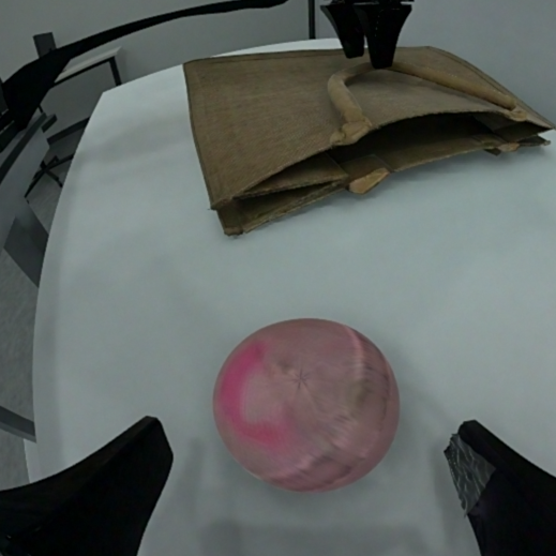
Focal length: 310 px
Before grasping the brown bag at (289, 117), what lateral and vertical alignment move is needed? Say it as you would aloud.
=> Left one inch / up six inches
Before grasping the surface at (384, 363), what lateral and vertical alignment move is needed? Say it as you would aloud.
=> Right one inch / up one inch
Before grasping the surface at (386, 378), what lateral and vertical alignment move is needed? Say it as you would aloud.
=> Right one inch / up one inch
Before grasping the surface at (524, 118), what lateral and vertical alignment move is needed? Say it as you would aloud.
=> Right eight inches / up six inches
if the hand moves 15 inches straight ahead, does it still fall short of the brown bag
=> No
